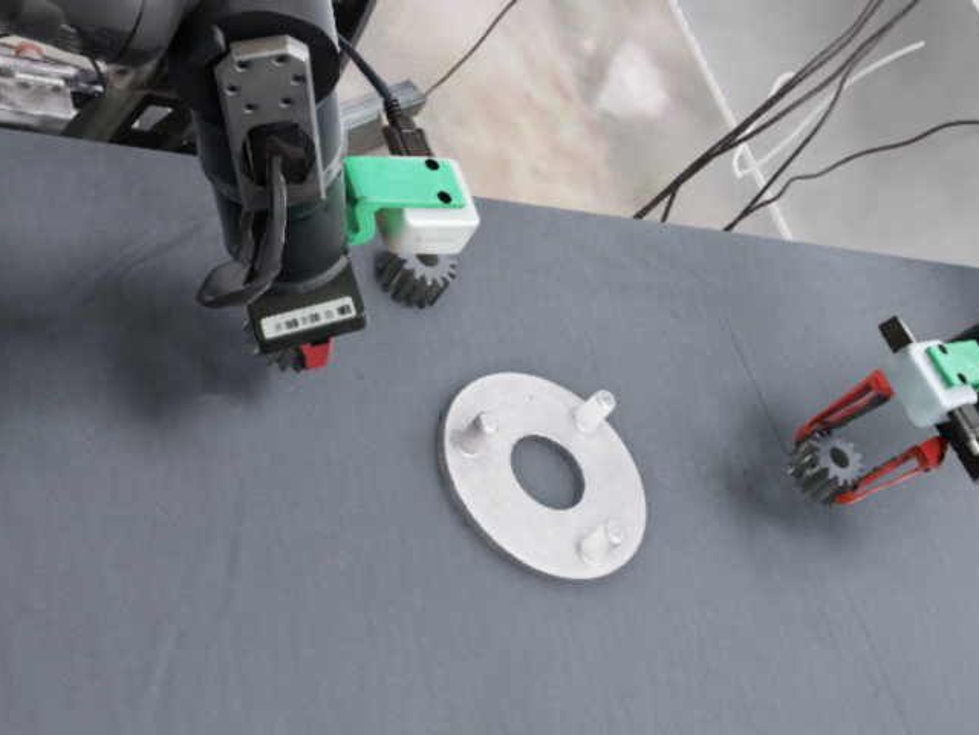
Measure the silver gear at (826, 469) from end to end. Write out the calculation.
Actual size ≈ 3.9 cm
Edges: (804, 442), (844, 490)
Size in the image = √((844 − 804)² + (490 − 442)²) = 62 px
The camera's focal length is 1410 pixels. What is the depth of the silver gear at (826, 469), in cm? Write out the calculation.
Distance from the camera = focal length × actual size ÷ size in the image = 1410 × 3.9 ÷ 62 = 88.7 cm
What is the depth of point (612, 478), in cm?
84.5
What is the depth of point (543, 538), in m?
0.790
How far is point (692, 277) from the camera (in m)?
1.016
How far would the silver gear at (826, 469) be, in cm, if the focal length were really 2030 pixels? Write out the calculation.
Distance from the camera = focal length × actual size ÷ size in the image = 2030 × 3.9 ÷ 62 = 127.7 cm
